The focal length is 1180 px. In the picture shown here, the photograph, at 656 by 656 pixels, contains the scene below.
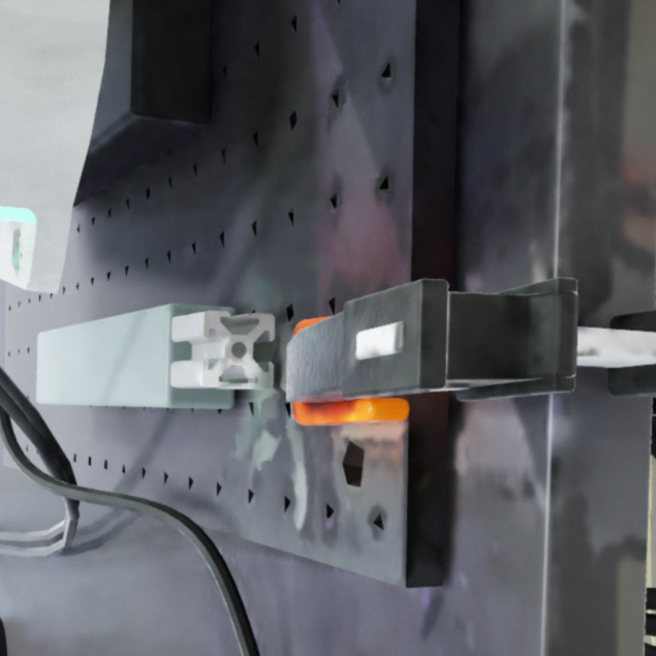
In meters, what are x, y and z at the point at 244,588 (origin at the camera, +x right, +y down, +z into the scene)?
(-0.026, 0.081, 0.360)

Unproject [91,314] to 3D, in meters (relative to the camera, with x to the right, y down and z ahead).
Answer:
(-0.101, -0.006, 0.501)

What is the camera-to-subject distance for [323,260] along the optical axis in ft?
0.975

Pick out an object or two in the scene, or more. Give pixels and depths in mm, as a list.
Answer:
- clamp (367,346): 200 mm

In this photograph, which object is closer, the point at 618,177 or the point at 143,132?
the point at 618,177

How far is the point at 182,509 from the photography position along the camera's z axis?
0.387 meters

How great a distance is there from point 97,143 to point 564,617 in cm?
24.5

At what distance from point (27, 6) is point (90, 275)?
0.664 feet

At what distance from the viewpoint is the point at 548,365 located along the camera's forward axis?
193mm

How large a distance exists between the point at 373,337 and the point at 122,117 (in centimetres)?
19.9

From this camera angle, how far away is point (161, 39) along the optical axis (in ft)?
1.201

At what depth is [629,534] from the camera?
233mm

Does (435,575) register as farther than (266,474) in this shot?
No

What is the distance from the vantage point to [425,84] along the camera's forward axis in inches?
10.27

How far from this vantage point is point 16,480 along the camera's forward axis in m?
0.680

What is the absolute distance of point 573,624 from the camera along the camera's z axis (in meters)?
0.226

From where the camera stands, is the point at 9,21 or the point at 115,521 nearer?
the point at 9,21

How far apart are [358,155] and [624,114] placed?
6.9 cm
